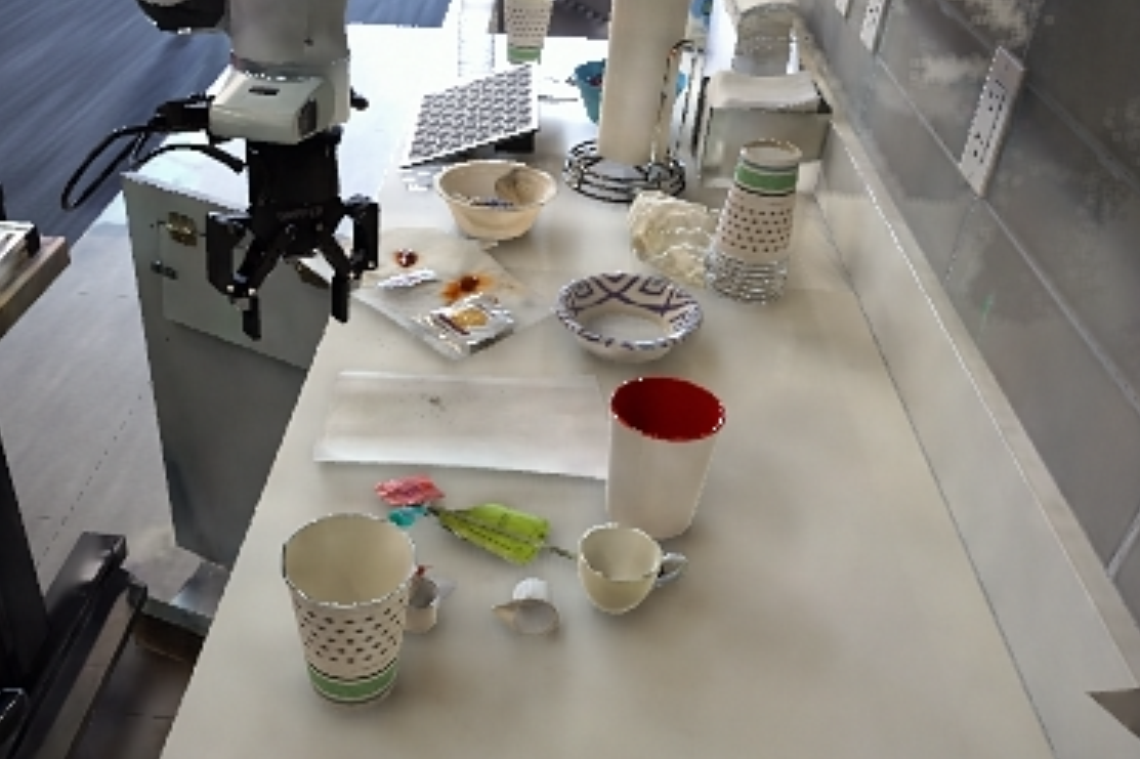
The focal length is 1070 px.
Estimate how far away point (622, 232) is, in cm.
134.4
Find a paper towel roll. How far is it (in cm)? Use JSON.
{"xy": [625, 87], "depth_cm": 135.7}
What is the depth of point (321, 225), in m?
0.84
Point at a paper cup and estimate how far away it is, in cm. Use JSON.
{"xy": [342, 594], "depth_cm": 74.7}
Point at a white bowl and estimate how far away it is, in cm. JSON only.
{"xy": [487, 173], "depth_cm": 137.5}
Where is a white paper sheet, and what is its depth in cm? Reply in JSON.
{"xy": [471, 419], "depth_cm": 100.3}
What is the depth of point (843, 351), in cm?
112.1
